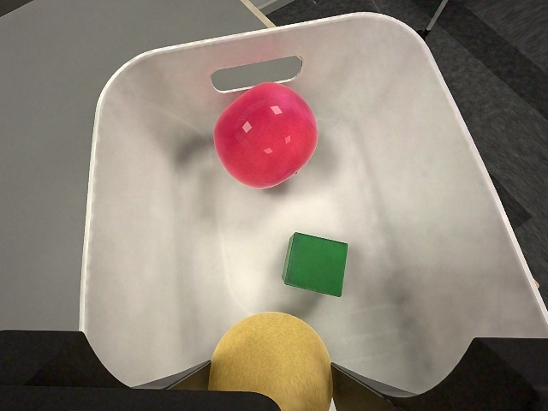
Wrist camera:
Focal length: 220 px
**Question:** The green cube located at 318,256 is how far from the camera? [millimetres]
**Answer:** 162 mm

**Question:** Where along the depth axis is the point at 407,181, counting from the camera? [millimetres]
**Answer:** 173 mm

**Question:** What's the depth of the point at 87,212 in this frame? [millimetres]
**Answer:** 113 mm

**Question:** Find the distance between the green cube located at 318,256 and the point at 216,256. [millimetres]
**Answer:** 92 mm

